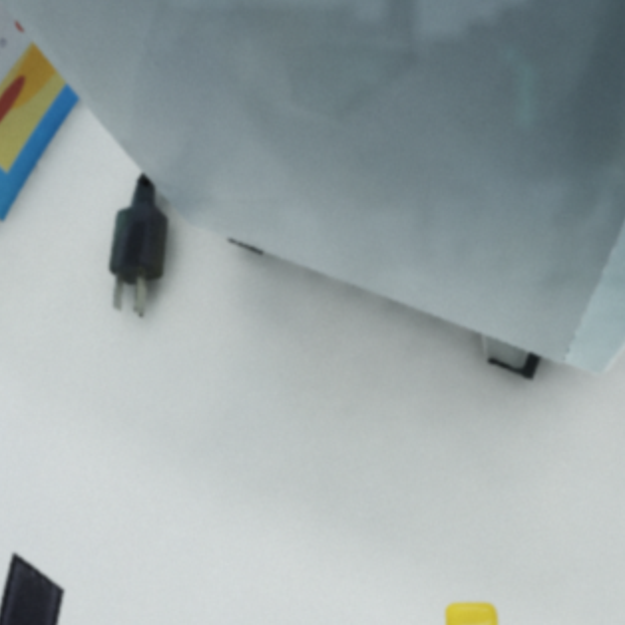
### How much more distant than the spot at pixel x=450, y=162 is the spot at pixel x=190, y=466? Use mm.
135

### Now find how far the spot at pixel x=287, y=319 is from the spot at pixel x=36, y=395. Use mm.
145

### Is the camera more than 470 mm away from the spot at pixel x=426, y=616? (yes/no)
No.

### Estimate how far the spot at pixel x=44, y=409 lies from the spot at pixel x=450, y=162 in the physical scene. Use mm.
249

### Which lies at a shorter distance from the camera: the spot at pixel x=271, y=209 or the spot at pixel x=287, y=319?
spot at pixel x=271, y=209

